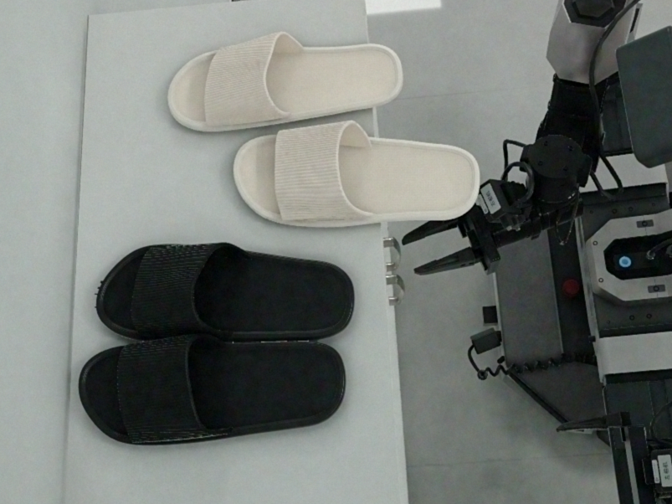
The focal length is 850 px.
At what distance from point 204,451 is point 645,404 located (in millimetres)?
713

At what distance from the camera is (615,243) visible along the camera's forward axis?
1.32 metres

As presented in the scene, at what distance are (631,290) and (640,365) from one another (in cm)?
11.4

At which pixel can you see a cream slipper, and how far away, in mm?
[392,170], 874 mm

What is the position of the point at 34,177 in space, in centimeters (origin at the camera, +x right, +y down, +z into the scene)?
(-28.2, -7.0, 79.8)

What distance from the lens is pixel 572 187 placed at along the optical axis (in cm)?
91.1

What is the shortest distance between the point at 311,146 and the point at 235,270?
0.15 meters

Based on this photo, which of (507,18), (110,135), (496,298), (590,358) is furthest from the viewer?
(507,18)

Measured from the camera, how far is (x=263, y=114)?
2.877ft

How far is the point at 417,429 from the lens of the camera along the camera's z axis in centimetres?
167.4

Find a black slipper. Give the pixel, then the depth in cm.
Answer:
(207, 393), 81.8 cm

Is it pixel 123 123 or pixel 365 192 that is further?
pixel 123 123

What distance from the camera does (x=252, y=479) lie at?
0.80 m

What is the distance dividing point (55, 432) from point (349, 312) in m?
0.30

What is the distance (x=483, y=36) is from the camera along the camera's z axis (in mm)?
1935

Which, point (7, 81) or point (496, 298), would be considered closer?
point (7, 81)

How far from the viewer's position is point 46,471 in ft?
2.54

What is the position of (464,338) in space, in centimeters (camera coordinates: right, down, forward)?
(26.0, 17.6, 172.2)

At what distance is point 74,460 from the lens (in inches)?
32.33
